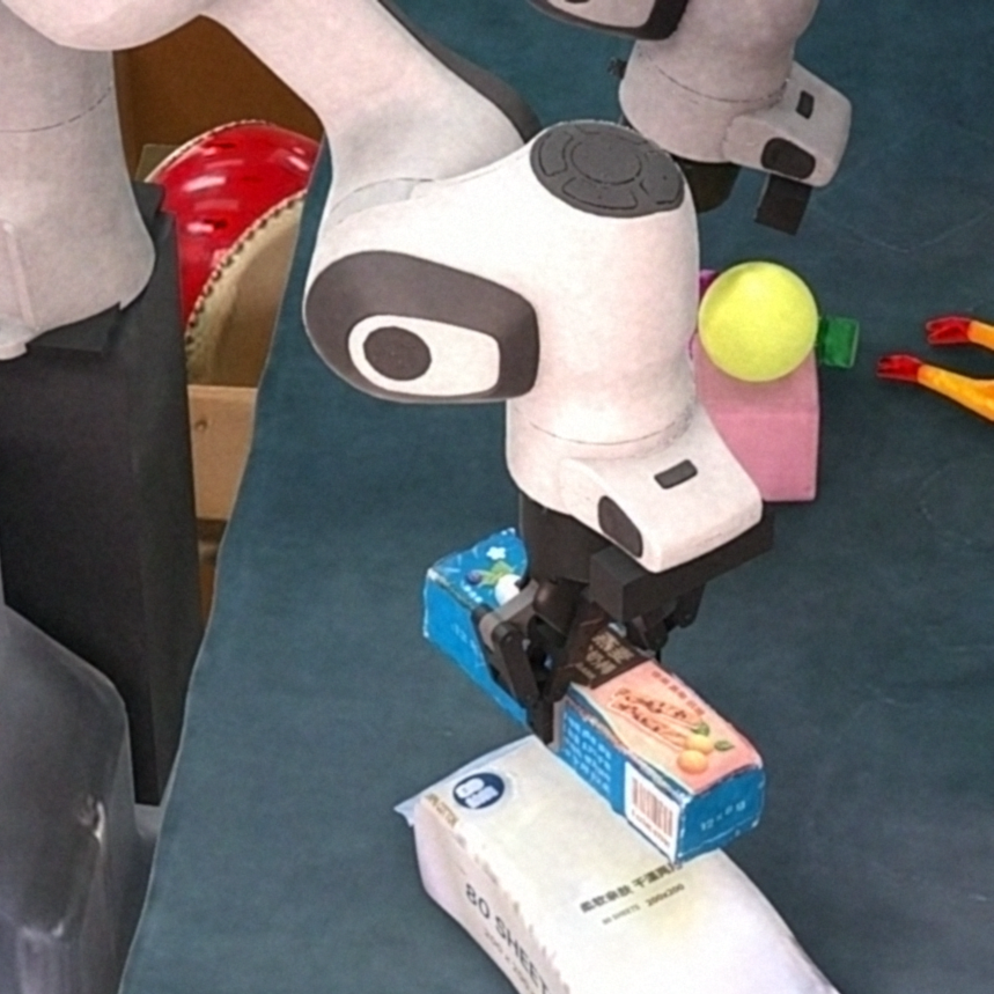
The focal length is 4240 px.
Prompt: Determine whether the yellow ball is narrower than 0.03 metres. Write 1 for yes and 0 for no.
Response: 0

